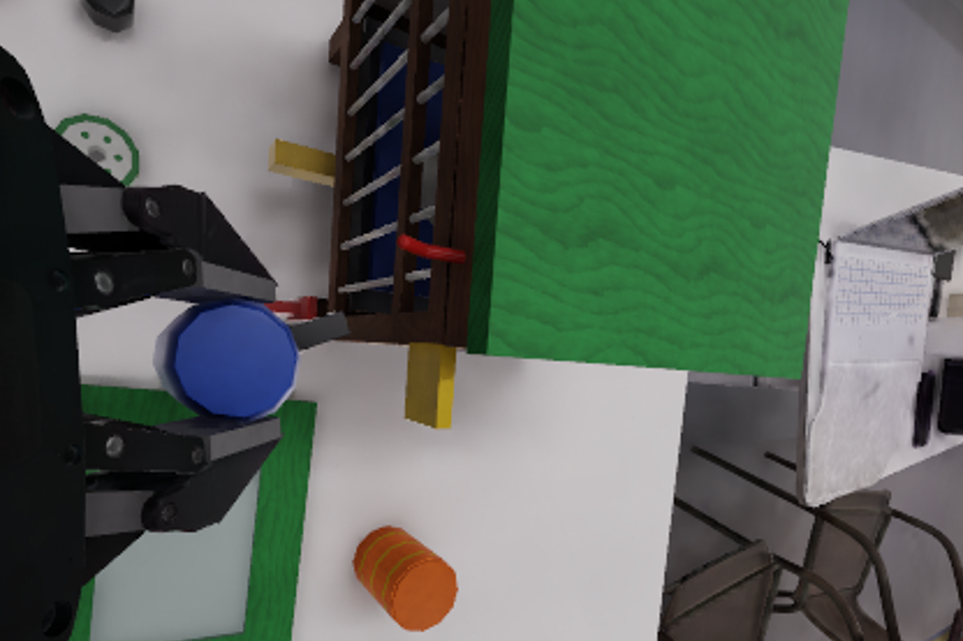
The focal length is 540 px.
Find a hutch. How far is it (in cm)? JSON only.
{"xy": [633, 244], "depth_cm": 18.7}
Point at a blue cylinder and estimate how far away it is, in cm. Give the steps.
Position in the image: (239, 373)
Opposite edges: (240, 424), (256, 303)
Size in the image = sqrt((256 - 240)^2 + (424 - 303)^2) = 122 px
True size ≈ 3.3 cm
Depth = focal length * true size / size in the image = 540 * 3.3 / 122 = 14.6 cm
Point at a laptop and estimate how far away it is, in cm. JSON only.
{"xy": [894, 295], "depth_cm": 98.1}
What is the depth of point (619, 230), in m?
0.182
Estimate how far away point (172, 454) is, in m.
0.118
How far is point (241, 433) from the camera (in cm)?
14.3
